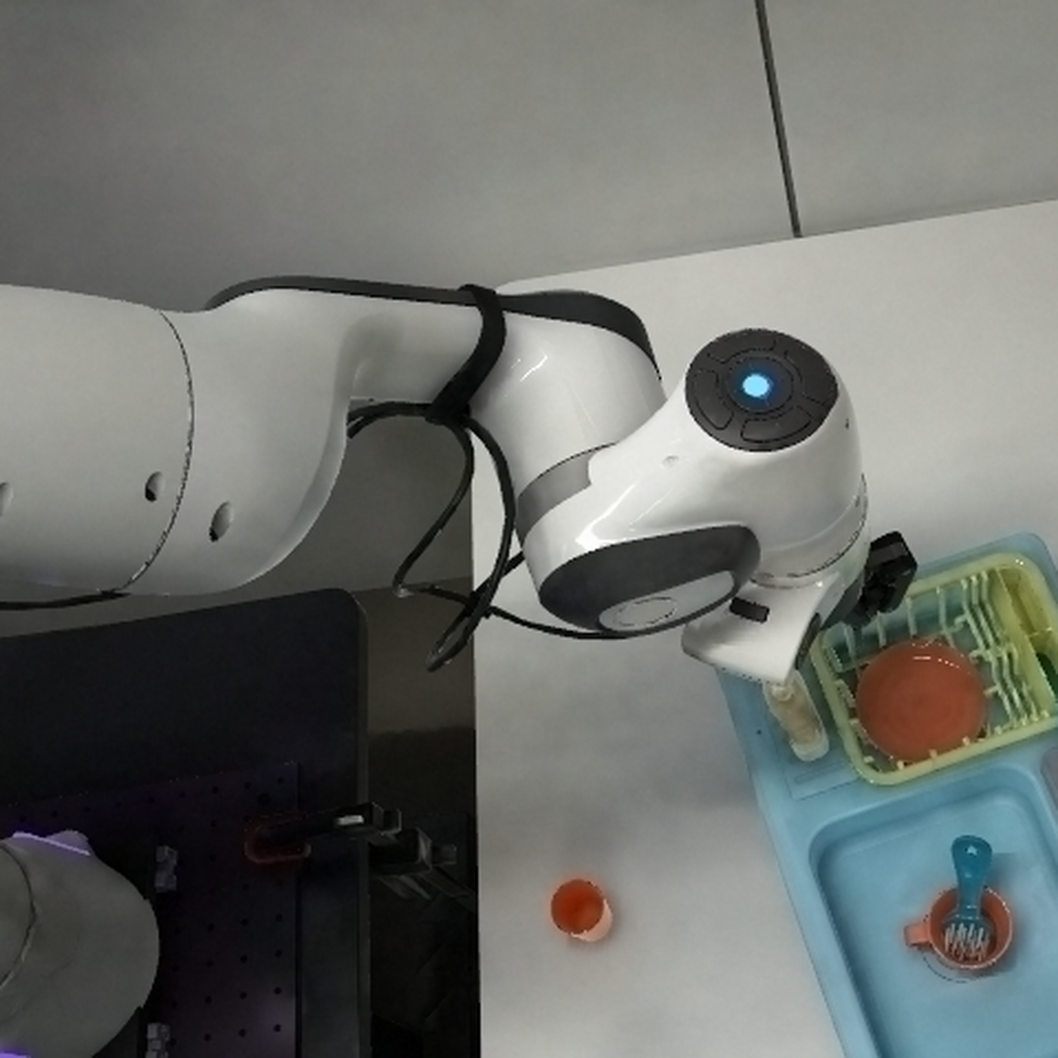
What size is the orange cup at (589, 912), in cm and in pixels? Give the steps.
Actual span ≈ 4.8 cm
Edge pixels: (554, 895), (610, 922)
Apparent span = sqrt((610 - 554)^2 + (922 - 895)^2) = 62 px
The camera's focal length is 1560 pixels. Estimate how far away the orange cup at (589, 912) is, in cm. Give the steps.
Distance from the camera = focal length * actual span / apparent span = 1560 * 4.8 / 62 = 120.8 cm
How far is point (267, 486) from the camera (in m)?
0.581
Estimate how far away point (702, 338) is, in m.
1.415
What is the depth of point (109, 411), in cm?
53.6
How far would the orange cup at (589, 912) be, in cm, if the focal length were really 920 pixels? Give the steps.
Distance from the camera = focal length * actual span / apparent span = 920 * 4.8 / 62 = 71.2 cm
